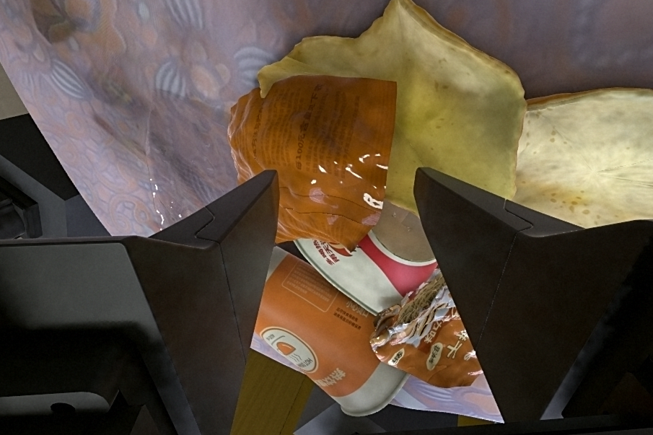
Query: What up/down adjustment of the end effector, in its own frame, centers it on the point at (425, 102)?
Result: 13 mm up
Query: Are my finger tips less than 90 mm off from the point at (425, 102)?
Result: yes
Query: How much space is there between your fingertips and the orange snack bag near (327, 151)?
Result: 22 mm
